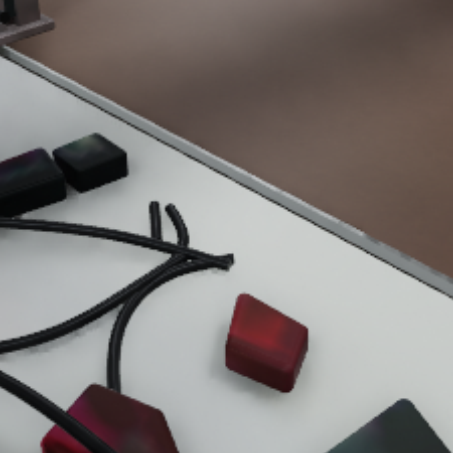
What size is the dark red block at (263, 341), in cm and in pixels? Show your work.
True size ≈ 2.8 cm
Opposite edges: (229, 327), (303, 359)
Size in pixels = √((303 - 229)² + (359 - 327)²) = 81 px
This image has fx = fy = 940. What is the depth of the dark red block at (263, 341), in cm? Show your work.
Distance = focal length × true size / size in pixels = 940 × 2.8 / 81 = 32.5 cm
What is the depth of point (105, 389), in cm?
29.5
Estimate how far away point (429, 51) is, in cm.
51.3
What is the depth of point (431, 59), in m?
0.504
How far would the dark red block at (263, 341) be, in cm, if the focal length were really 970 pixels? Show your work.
Distance = focal length × true size / size in pixels = 970 × 2.8 / 81 = 33.5 cm
